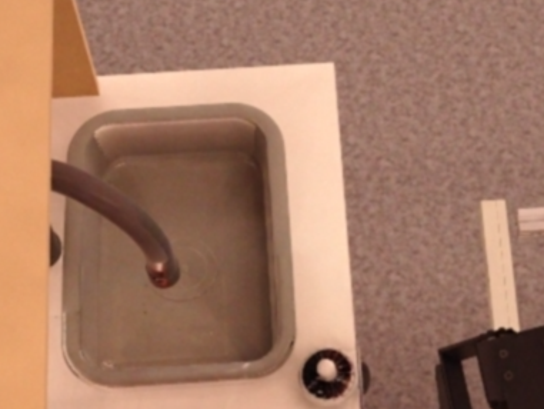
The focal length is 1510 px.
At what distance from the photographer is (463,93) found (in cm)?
200.4

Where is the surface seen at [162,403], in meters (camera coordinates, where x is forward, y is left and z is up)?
(1.175, 0.085, -0.155)

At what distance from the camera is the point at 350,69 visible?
2026 mm

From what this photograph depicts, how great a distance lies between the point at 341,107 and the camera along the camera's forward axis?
2002 millimetres

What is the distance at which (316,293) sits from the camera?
1.21 meters

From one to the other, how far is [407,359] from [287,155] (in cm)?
65.4

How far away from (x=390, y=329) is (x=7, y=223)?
3.763 ft

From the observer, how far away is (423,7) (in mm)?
2062

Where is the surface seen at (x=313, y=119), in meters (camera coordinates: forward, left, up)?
(1.274, -0.035, 0.072)

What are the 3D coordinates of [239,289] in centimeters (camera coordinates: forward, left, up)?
(127.8, 2.8, -7.2)

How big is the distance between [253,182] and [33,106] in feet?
1.76

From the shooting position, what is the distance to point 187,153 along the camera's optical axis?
1327 millimetres

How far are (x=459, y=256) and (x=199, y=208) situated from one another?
2.200 ft

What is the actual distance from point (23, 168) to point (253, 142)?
1.744 feet

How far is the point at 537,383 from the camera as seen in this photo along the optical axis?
30.66 inches

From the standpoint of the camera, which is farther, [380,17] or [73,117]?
[380,17]

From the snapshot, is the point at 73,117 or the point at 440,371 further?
the point at 73,117

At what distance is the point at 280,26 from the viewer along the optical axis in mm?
2057

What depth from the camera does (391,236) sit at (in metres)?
1.92

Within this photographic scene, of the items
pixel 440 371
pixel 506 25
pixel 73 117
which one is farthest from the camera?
pixel 506 25

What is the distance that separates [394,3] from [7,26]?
51.18 inches

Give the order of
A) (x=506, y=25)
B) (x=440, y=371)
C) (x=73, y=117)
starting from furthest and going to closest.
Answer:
(x=506, y=25) > (x=73, y=117) > (x=440, y=371)
